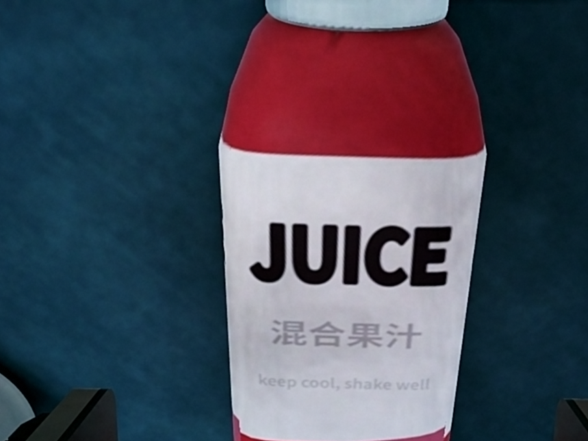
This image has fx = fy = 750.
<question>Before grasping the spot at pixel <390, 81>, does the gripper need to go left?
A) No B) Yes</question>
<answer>A</answer>
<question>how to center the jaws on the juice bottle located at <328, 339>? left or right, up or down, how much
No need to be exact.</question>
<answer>0 cm to the left, 1 cm up</answer>
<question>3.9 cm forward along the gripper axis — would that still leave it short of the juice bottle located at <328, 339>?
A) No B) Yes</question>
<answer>A</answer>
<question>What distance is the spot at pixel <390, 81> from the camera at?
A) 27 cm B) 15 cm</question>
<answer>B</answer>
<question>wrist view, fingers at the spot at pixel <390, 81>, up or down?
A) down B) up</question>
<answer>B</answer>
